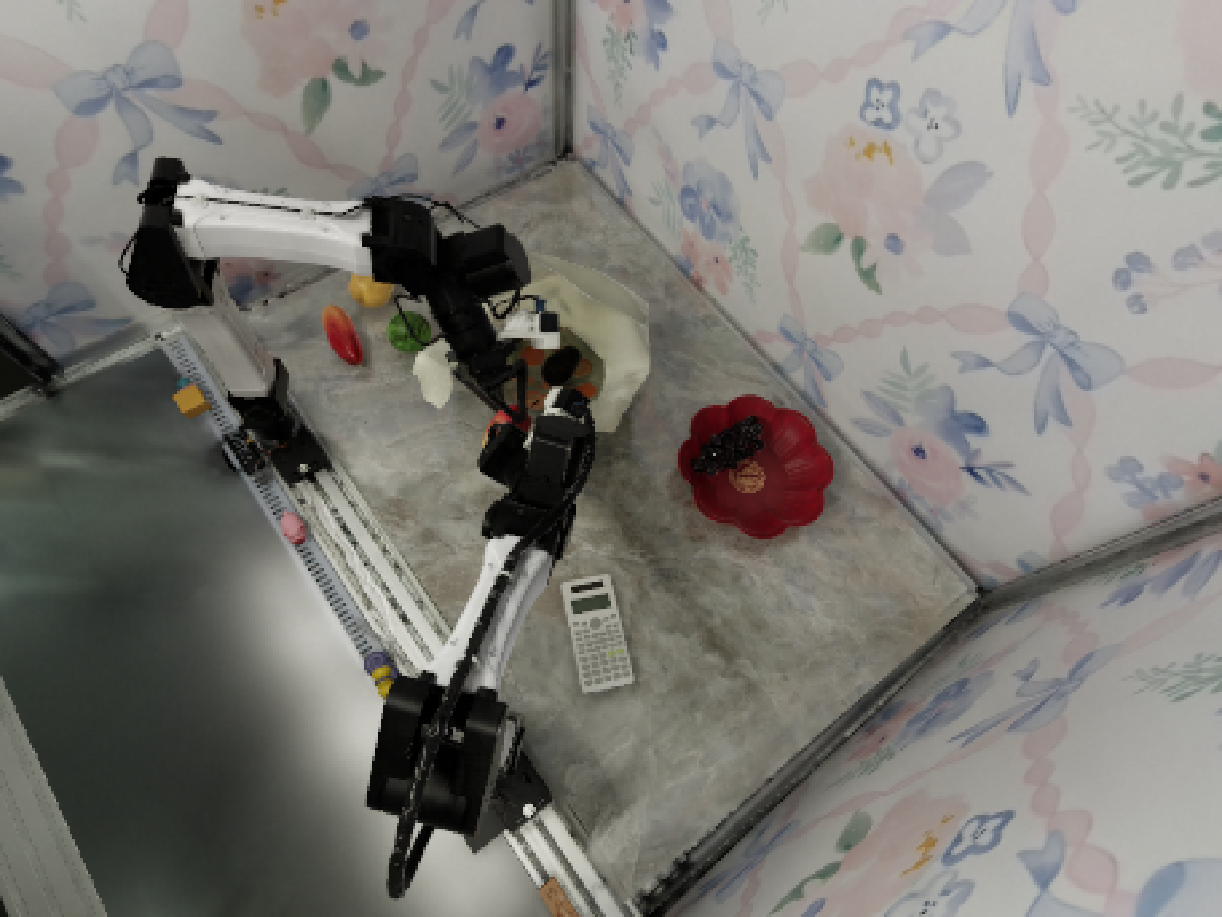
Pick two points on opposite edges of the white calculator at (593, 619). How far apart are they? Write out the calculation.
True size ≈ 16.3 cm
Edge pixels: (584, 579), (609, 688)
Apparent size = √((609 − 584)² + (688 − 579)²) = 112 px
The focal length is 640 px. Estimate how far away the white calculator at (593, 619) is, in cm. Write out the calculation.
Depth = focal length × true size / apparent size = 640 × 16.3 / 112 = 93.1 cm
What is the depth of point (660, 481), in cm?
106.7
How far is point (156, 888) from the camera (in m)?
0.80
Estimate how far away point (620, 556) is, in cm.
101.3
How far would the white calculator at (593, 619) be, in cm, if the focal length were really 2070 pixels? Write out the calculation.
Depth = focal length × true size / apparent size = 2070 × 16.3 / 112 = 301.3 cm
